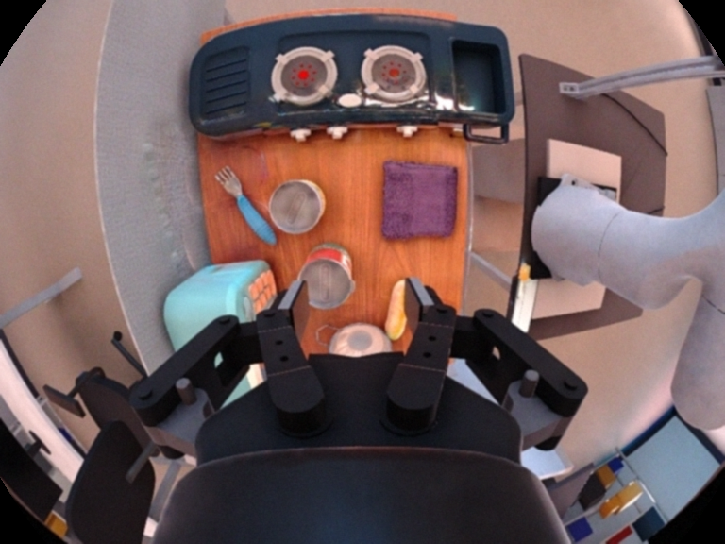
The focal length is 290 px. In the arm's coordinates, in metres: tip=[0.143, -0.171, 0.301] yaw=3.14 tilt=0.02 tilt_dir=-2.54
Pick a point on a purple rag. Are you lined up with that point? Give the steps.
Purple rag: at (408, 211)
Going straight down, the gripper lands at: (352, 222)
Gap right in the image ≈ 0.076 m
Gap up in the image ≈ 0.017 m
Image right, in the arm's axes = (cos(yaw), sin(yaw)) = (cos(3.14), sin(3.14)) = (-1.000, 0.002)
Image up, in the arm's axes = (-sin(yaw), cos(yaw)) = (-0.002, -1.000)
Move = gap right × image right + gap up × image up = 0.076 × (-1.000, 0.002) + 0.017 × (-0.002, -1.000) = (-0.076, -0.017) m
New position = tip + move = (0.143, -0.171) + (-0.076, -0.017) = (0.067, -0.188) m
Distance to move = √((-0.076)² + (-0.017)²) = 0.078 m
Lined up (within 0.02 m)? 0.078 ≥ 0.02, so no
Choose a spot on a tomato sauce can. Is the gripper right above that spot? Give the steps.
Tomato sauce can: at (317, 270)
Going straight down, the gripper lands at: (352, 222)
Gap right in the image ≈ -0.045 m
Gap up in the image ≈ -0.045 m
Image right, in the arm's axes = (cos(yaw), sin(yaw)) = (cos(3.14), sin(3.14)) = (-1.000, 0.002)
Image up, in the arm's axes = (-sin(yaw), cos(yaw)) = (-0.002, -1.000)
Move = gap right × image right + gap up × image up = -0.045 × (-1.000, 0.002) + (-0.045) × (-0.002, -1.000) = (0.045, 0.045) m
New position = tip + move = (0.143, -0.171) + (0.045, 0.045) = (0.188, -0.126) m
Distance to move = √(0.045² + 0.045²) = 0.064 m
Lined up (within 0.02 m)? 0.064 ≥ 0.02, so no
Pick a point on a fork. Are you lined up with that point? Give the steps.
Fork: at (235, 192)
Going straight down, the gripper lands at: (352, 222)
Gap right in the image ≈ -0.168 m
Gap up in the image ≈ 0.055 m
Image right, in the arm's axes = (cos(yaw), sin(yaw)) = (cos(3.14), sin(3.14)) = (-1.000, 0.002)
Image up, in the arm's axes = (-sin(yaw), cos(yaw)) = (-0.002, -1.000)
Move = gap right × image right + gap up × image up = -0.168 × (-1.000, 0.002) + 0.055 × (-0.002, -1.000) = (0.168, -0.055) m
New position = tip + move = (0.143, -0.171) + (0.168, -0.055) = (0.311, -0.226) m
Distance to move = √(0.168² + (-0.055)²) = 0.177 m
Lined up (within 0.02 m)? 0.177 ≥ 0.02, so no
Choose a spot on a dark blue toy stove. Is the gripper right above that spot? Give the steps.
Dark blue toy stove: at (382, 49)
Going straight down, the gripper lands at: (352, 222)
Gap right in the image ≈ 0.042 m
Gap up in the image ≈ 0.233 m
Image right, in the arm's axes = (cos(yaw), sin(yaw)) = (cos(3.14), sin(3.14)) = (-1.000, 0.002)
Image up, in the arm's axes = (-sin(yaw), cos(yaw)) = (-0.002, -1.000)
Move = gap right × image right + gap up × image up = 0.042 × (-1.000, 0.002) + 0.233 × (-0.002, -1.000) = (-0.042, -0.233) m
New position = tip + move = (0.143, -0.171) + (-0.042, -0.233) = (0.101, -0.404) m
Distance to move = √((-0.042)² + (-0.233)²) = 0.237 m
Lined up (within 0.02 m)? 0.237 ≥ 0.02, so no
